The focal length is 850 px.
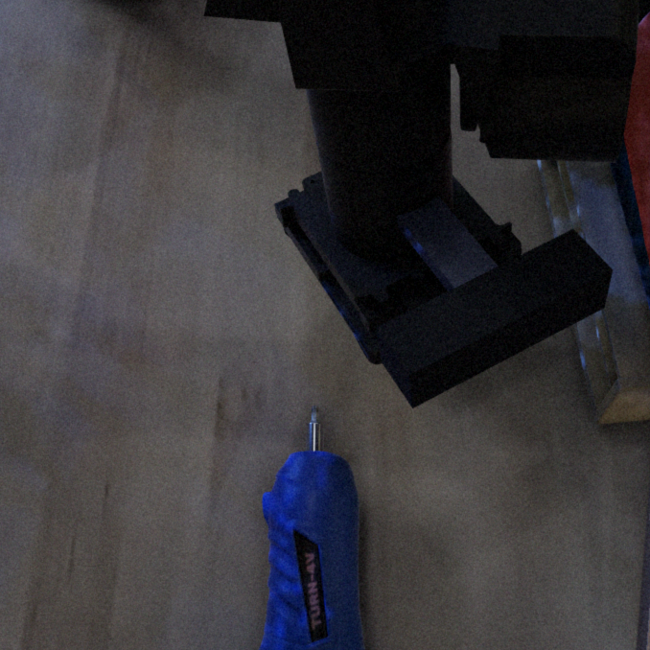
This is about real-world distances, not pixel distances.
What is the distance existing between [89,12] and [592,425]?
0.46 metres

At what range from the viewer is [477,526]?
0.46m

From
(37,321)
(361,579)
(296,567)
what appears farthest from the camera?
(37,321)

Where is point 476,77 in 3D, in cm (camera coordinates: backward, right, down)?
(-28.6, 5.1, -8.4)

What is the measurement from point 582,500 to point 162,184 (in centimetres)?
32.6

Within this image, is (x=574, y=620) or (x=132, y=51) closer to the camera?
(x=574, y=620)

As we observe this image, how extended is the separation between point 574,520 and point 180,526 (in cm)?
21.4

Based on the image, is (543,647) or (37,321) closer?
(543,647)

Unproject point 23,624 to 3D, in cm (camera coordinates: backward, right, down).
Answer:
(-44.9, -15.9, 15.8)

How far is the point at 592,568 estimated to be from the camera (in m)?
0.45

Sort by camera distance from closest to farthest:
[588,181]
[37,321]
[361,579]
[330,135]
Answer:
[330,135] → [361,579] → [588,181] → [37,321]

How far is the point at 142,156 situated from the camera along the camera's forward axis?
57.0 cm

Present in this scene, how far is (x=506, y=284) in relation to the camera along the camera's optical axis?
0.33 metres

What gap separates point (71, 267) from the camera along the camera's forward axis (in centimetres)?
53.7

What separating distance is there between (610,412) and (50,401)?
318 mm

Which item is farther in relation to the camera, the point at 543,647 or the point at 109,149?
the point at 109,149

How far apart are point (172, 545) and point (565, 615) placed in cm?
21.1

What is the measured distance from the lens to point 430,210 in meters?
0.35

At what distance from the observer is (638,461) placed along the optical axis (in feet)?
1.54

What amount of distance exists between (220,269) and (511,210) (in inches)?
7.39

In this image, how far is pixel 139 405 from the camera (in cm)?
49.7

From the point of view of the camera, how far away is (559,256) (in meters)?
0.33

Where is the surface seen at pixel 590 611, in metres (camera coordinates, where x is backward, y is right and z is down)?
(-0.438, 0.137, 0.148)
